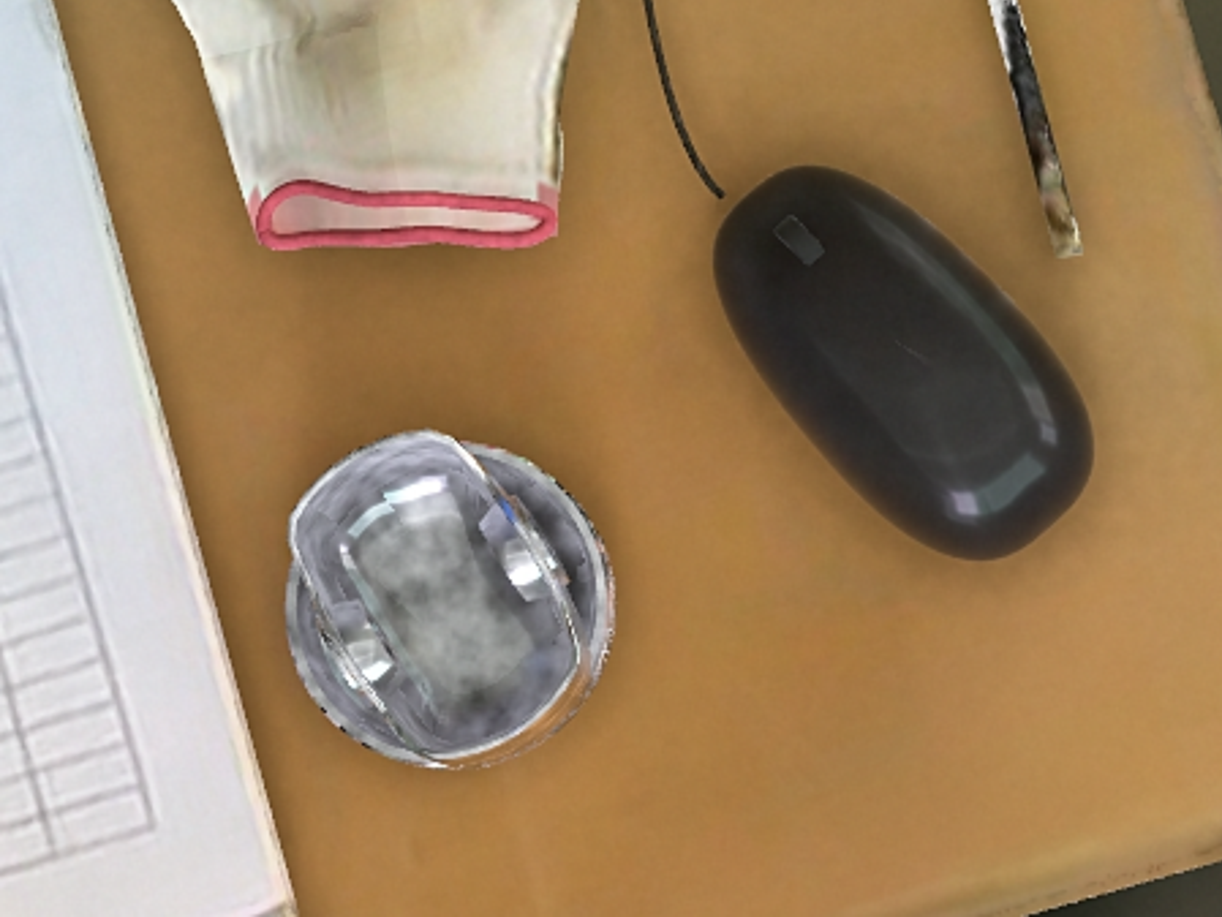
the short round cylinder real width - 80 mm
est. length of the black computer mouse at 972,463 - 110 mm
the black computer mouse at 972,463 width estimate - 59 mm
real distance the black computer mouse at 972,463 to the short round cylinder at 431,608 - 139 mm
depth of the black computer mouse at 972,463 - 913 mm
